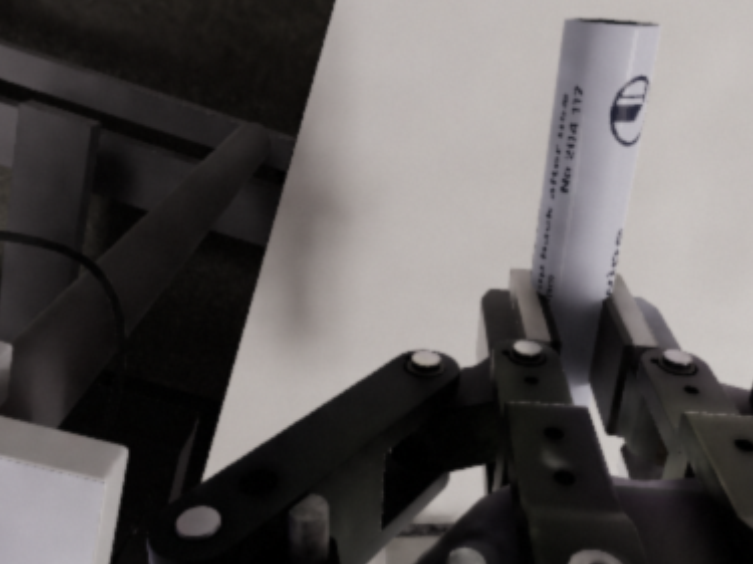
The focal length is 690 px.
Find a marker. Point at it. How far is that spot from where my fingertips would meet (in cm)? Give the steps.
Where the fingertips would meet: at (560, 308), depth ≈ 17.0 cm
Marker: at (581, 257), depth ≈ 14.6 cm
Ahead = object depth - fingertip depth = 14.6 - 17.0 = -2.4 cm
Right of the fingertips ≈ 0.0 cm
Down from the fingertips ≈ -1.1 cm
Distance = √(ahead² + right² + down²) = √((-2.4)² + 0.0² + (-1.1)²) = 2.6 cm
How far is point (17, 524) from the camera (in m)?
0.259
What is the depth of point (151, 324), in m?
1.054
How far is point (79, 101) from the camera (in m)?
0.832
